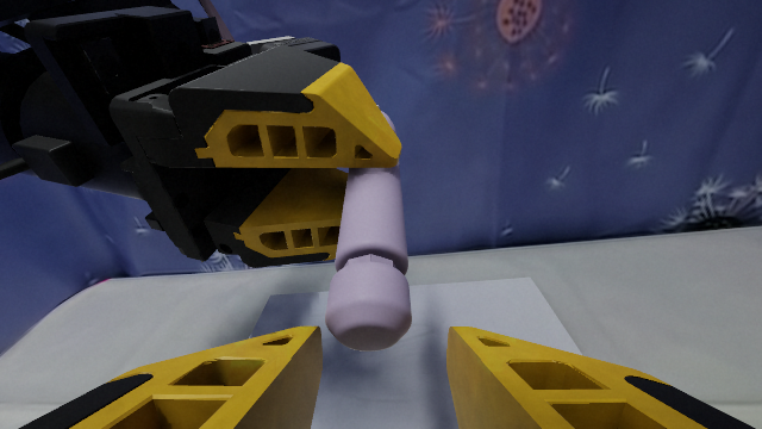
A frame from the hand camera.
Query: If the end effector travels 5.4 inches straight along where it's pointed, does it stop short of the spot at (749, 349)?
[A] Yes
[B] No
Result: B
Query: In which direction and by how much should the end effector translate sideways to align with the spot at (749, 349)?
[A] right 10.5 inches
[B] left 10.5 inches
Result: A
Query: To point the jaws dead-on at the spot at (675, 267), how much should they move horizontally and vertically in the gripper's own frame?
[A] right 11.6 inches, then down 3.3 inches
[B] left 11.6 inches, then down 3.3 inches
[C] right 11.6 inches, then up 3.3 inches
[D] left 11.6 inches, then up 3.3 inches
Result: A
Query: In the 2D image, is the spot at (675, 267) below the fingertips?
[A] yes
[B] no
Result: B
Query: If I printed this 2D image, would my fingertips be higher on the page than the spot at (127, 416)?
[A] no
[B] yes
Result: B
